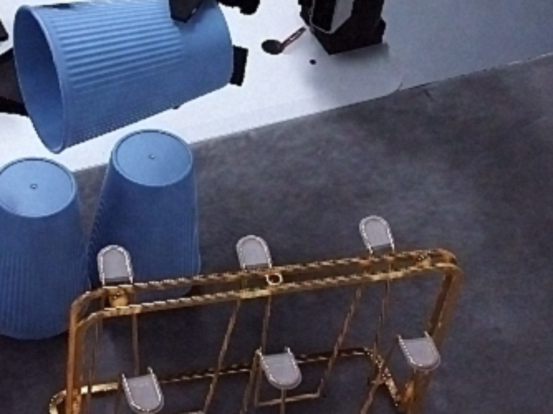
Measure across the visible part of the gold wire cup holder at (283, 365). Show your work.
Real span ≈ 21.3 cm
Edge pixels: (68, 357), (440, 357)
Span in pixels = 440 − 68 = 372 px
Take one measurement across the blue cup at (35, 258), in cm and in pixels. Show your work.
Real span ≈ 12.6 cm
Edge pixels: (20, 339), (55, 160)
Span in pixels = √((55 − 20)² + (339 − 160)²) = 182 px
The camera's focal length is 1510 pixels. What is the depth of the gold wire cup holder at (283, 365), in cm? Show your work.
Depth = focal length × real span / span in pixels = 1510 × 21.3 / 372 = 86.5 cm
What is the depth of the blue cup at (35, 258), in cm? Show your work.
Depth = focal length × real span / span in pixels = 1510 × 12.6 / 182 = 104.5 cm
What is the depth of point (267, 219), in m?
1.135
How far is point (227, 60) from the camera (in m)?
0.850
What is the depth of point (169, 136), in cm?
103.6
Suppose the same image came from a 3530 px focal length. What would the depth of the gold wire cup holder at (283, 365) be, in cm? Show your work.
Depth = focal length × real span / span in pixels = 3530 × 21.3 / 372 = 202.1 cm
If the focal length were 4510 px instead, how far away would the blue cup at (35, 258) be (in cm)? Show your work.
Depth = focal length × real span / span in pixels = 4510 × 12.6 / 182 = 312.2 cm
